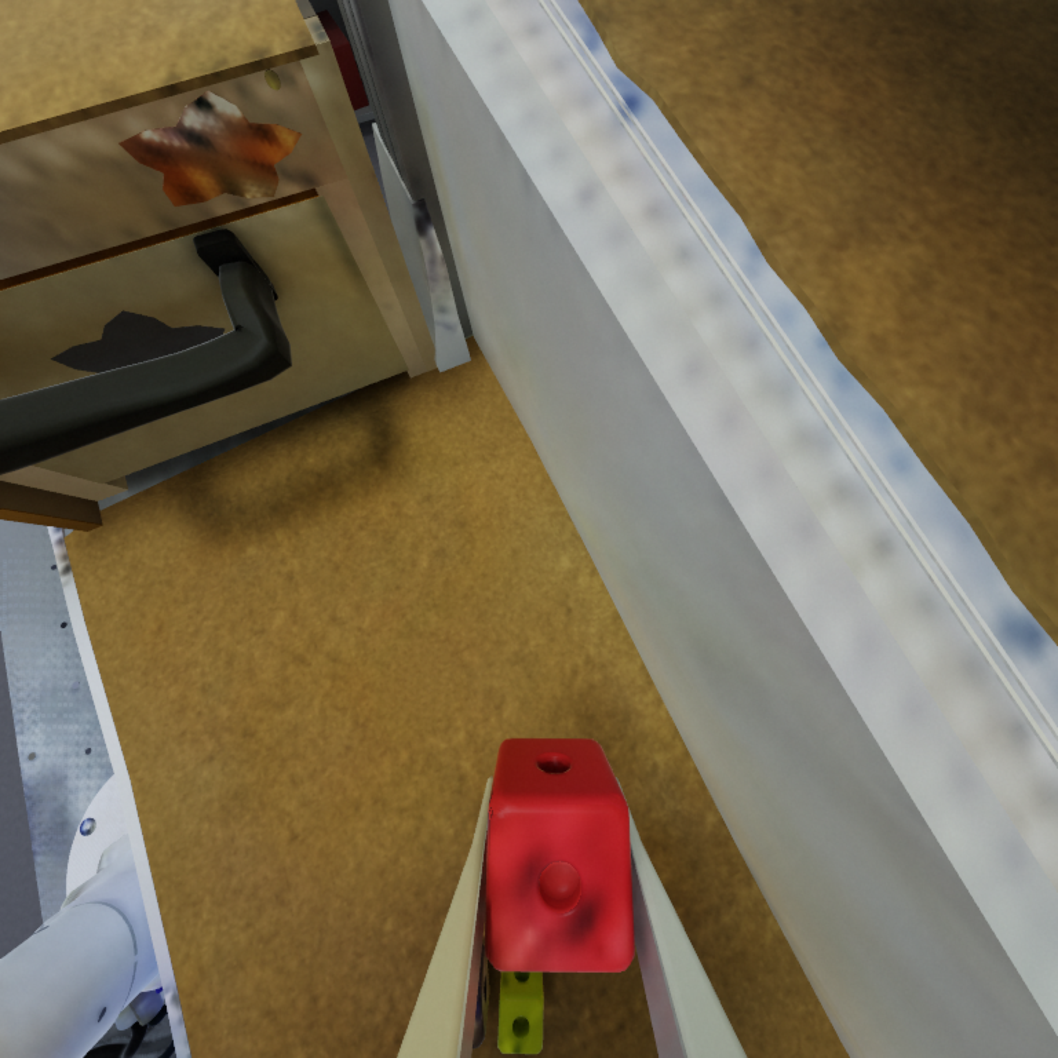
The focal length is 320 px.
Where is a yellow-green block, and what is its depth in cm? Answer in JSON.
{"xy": [520, 1004], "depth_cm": 23.4}
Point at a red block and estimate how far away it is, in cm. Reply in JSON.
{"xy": [536, 864], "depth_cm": 7.1}
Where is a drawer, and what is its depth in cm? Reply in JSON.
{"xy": [142, 307], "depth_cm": 21.3}
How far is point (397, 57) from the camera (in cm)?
18.3
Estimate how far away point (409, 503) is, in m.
0.343
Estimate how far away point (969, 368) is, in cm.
10.1
